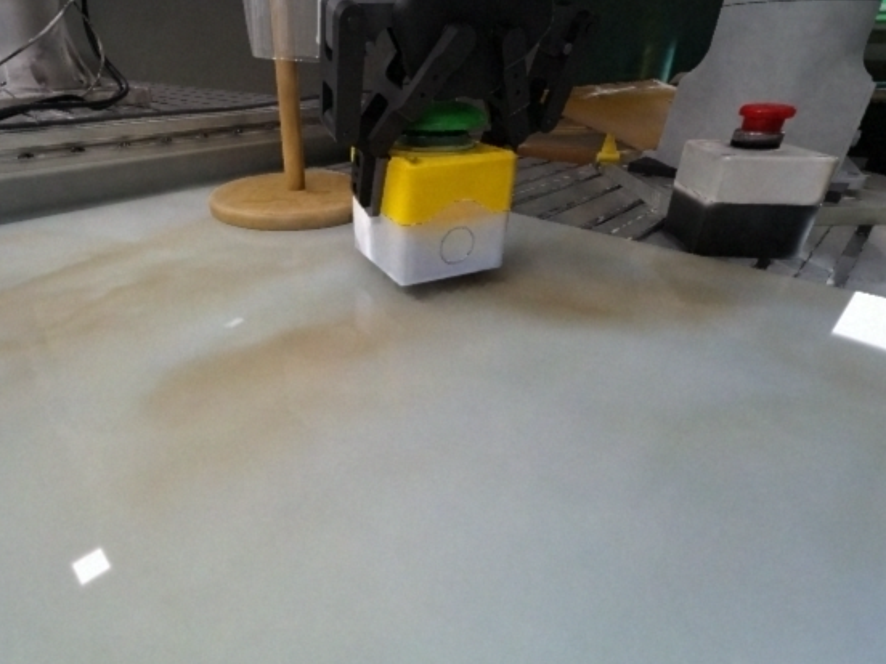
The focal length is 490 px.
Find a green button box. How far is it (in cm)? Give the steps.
Pixel: (448, 231)
Edges: (385, 186), (510, 204)
Apparent size = √((510 − 385)² + (204 − 186)²) = 126 px
Physical size ≈ 7.2 cm
Depth = focal length × physical size ÷ apparent size = 490 × 7.2 ÷ 126 = 28.0 cm
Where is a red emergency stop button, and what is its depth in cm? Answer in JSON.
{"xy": [734, 201], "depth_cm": 32.7}
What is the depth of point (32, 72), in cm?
53.8
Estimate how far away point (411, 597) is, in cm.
13.1
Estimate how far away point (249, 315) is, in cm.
27.0
